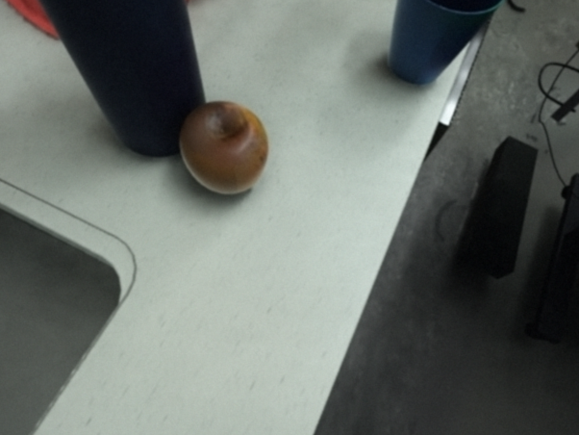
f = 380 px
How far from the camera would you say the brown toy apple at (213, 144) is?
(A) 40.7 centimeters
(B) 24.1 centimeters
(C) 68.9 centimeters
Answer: B
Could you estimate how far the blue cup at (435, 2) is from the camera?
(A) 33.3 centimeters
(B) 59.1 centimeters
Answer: A
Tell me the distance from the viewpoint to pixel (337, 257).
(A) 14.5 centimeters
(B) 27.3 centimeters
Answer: B
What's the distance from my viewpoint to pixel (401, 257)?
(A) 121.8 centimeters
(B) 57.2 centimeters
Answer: A
